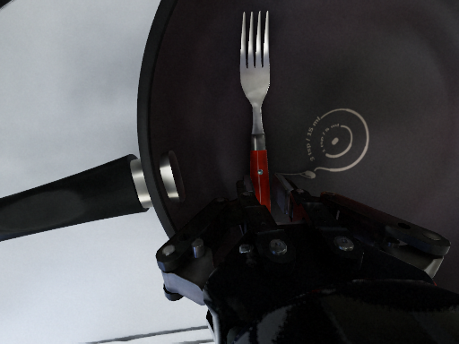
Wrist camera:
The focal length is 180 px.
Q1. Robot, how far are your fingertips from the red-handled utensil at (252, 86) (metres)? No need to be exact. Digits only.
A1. 0.09

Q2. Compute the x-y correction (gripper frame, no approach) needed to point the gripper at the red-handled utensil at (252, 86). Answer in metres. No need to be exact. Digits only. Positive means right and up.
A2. -0.01, 0.09

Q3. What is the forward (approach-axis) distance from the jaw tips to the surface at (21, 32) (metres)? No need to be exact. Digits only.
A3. 0.03

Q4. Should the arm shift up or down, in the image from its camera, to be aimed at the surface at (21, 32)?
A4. up

